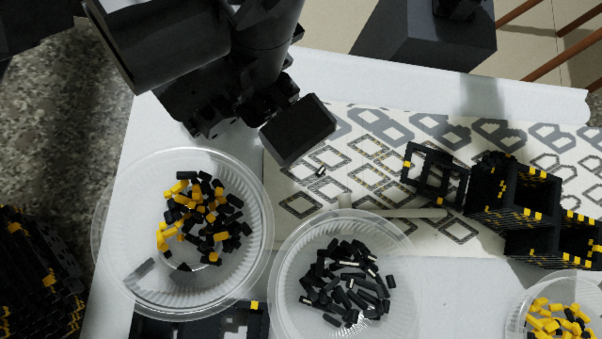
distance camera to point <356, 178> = 46.9 centimeters
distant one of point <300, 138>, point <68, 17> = Point <300, 138>
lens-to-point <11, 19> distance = 11.5 centimeters
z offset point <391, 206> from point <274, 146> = 15.5 centimeters
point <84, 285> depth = 39.3 centimeters
